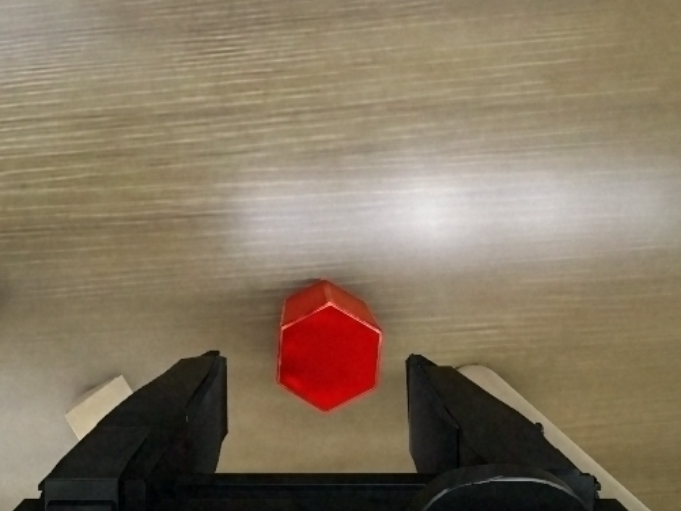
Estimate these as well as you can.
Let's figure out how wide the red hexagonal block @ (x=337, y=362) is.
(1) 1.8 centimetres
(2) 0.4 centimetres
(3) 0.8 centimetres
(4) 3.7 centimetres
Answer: 4
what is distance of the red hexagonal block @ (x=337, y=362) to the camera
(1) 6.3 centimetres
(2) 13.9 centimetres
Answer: 2
